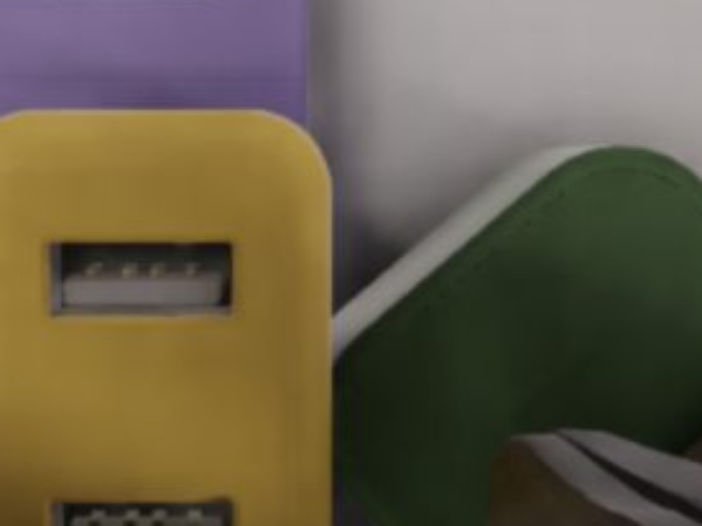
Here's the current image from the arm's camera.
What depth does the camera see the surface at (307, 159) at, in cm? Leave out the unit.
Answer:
12.1
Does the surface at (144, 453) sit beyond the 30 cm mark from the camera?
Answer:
No
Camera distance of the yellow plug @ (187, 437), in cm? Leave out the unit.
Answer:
12.0
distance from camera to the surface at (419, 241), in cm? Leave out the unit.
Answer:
19.9
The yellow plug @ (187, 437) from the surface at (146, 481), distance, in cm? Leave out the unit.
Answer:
0.4
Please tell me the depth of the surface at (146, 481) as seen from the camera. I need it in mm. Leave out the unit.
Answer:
120
